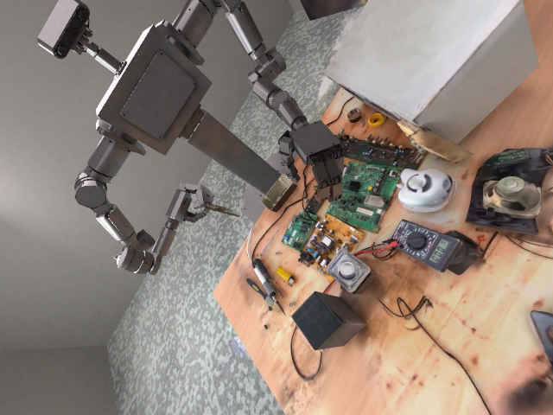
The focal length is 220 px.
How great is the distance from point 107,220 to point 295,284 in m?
0.68

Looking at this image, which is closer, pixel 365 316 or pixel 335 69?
pixel 365 316

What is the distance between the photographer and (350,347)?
0.54m

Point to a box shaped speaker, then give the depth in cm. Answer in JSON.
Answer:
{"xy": [346, 271], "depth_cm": 54.3}

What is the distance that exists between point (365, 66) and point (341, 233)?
16.93 inches

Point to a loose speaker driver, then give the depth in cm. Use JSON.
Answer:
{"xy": [508, 201], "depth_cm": 45.4}

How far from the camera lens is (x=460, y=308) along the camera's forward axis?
468mm

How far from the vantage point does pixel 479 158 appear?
54.5 cm

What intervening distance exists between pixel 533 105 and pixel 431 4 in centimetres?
31.5

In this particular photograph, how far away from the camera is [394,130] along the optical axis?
2.268 ft

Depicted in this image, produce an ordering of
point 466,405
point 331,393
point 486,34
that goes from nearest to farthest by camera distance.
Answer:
point 486,34 < point 466,405 < point 331,393

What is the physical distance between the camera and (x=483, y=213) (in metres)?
0.49

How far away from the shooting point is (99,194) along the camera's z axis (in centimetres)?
71.6

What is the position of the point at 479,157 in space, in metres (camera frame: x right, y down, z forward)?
(0.458, -0.113, 0.546)

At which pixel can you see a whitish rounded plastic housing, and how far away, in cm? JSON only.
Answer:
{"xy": [437, 189], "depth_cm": 50.4}

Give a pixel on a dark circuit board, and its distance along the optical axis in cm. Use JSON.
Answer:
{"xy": [358, 150], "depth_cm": 73.0}

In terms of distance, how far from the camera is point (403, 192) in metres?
0.54

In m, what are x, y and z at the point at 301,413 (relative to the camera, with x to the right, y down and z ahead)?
(0.057, 0.499, 0.546)

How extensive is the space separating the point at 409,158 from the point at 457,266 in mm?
286

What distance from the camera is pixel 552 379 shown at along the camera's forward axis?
380 mm

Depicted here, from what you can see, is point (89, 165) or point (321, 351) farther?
point (89, 165)
